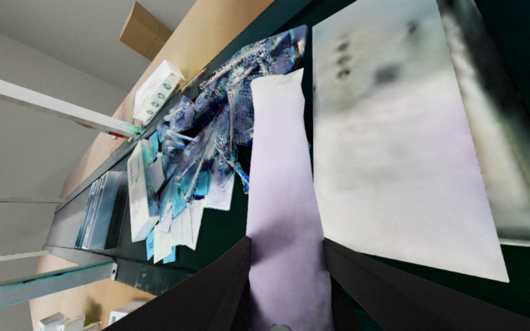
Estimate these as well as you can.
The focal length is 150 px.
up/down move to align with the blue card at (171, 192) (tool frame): down by 0.074 metres
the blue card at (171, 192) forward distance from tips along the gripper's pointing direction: 0.285 metres
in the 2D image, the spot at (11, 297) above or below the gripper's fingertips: below
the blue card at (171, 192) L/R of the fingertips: left
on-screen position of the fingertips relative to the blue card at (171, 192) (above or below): below
